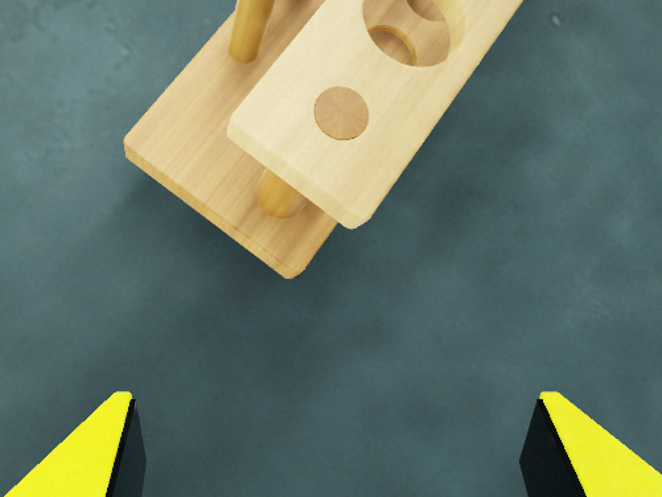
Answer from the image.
Input: how far from the wooden test tube rack near (327, 113) are the gripper tips right now
Report lengths in centimeters.
Output: Approximately 6.3 centimetres
Input: How far are the fingers' ends from the spot at pixel (79, 127)? Report lengths in centimeters.
Output: Approximately 16.4 centimetres
Input: Forward gap along the gripper's axis between gripper tips and the spot at pixel (334, 140)? Report lengths in centimeters.
Output: Approximately 4.1 centimetres
